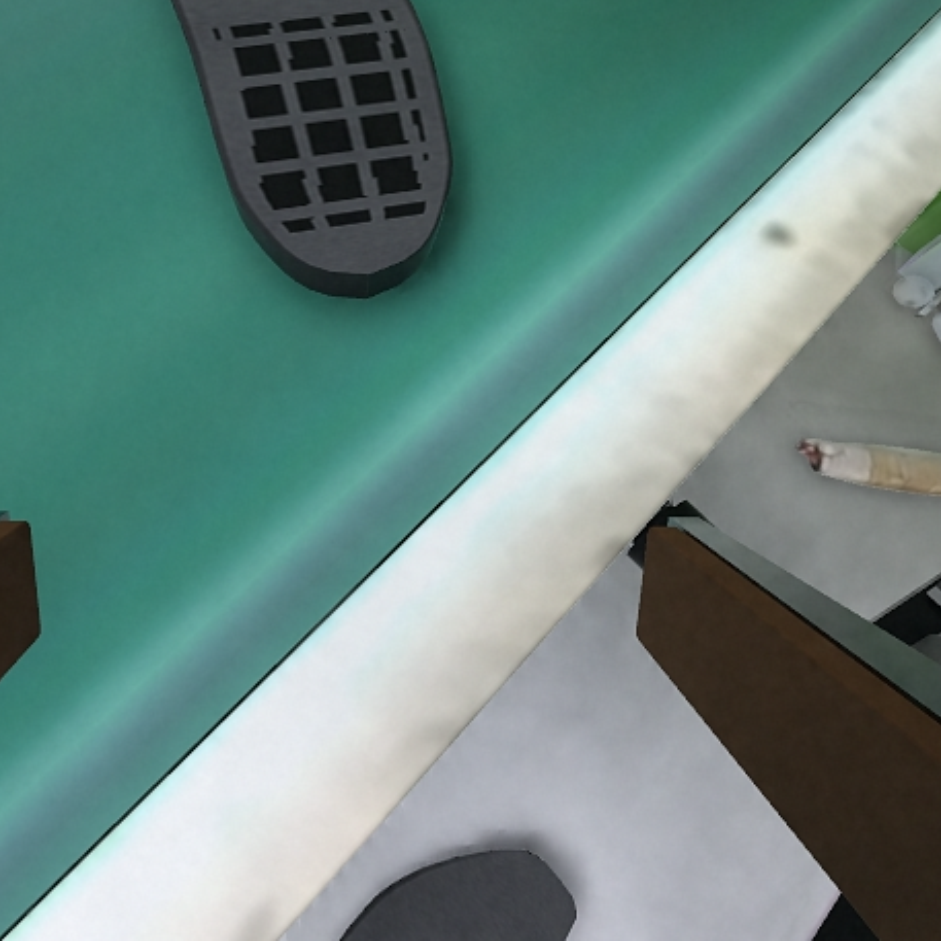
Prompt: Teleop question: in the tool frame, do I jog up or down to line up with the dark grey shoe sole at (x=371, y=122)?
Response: up

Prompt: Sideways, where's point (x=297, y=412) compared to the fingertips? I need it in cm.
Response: left 1.2 centimetres

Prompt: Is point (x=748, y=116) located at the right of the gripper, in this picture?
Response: yes

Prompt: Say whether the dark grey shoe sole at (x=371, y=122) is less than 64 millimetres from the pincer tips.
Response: no

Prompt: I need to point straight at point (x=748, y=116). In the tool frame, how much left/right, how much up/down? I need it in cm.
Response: right 11.4 centimetres; up 8.2 centimetres

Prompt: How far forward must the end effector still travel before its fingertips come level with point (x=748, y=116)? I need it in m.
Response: 0.128 metres

